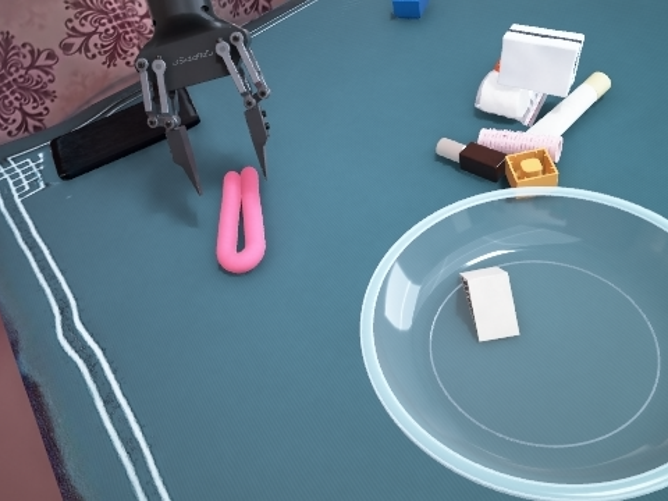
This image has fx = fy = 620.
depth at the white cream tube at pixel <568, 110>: 0.548 meters
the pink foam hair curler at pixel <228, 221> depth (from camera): 0.541 meters
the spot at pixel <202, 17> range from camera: 0.469 meters
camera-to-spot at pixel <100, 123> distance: 0.699 meters
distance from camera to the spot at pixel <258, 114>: 0.498 meters
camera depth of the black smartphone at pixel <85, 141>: 0.682 meters
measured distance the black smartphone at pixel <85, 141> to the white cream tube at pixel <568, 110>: 0.496 meters
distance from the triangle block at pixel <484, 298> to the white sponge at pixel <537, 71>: 0.218 meters
